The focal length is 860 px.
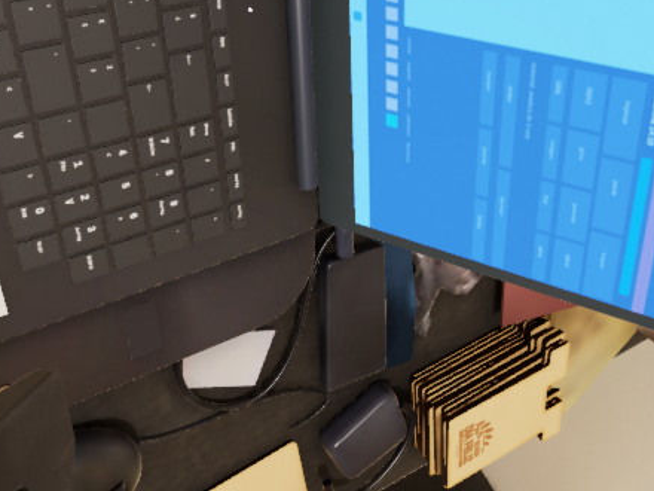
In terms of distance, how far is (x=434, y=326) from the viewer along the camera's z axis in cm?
57.9

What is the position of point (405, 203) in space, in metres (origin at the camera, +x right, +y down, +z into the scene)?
(0.038, -0.020, 0.408)

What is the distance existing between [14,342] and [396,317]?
0.241m

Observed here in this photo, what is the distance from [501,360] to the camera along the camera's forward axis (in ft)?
1.963

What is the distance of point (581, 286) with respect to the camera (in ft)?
1.220

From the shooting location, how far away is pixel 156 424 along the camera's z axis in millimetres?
483

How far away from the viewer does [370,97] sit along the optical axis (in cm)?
38.9

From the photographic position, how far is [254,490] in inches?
21.57

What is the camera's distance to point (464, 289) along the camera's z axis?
0.572m

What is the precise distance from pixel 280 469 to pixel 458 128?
0.278 meters

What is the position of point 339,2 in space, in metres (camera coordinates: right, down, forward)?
(0.006, -0.107, 0.375)

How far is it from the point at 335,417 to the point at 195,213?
21.8cm

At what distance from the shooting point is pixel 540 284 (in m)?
0.385

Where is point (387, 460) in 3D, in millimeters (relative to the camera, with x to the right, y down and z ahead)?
(44, 153, 618)

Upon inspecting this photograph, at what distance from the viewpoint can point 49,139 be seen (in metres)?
0.346
